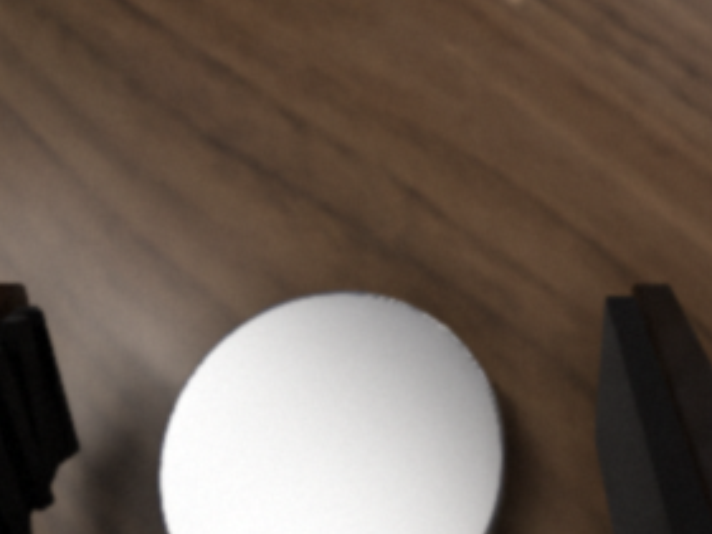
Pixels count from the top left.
Camera distance of the bottle cap @ x=373, y=530?
Close to 9.2 centimetres.
dist the bottle cap @ x=373, y=530 to the point at x=110, y=115?
Straight line: 7.3 centimetres.
Estimate, in the real 3D scene, the distance from the point at x=44, y=142 to the point at x=470, y=84.
~6.2 centimetres
Range to the point at x=500, y=320?
The depth is 11.2 centimetres.
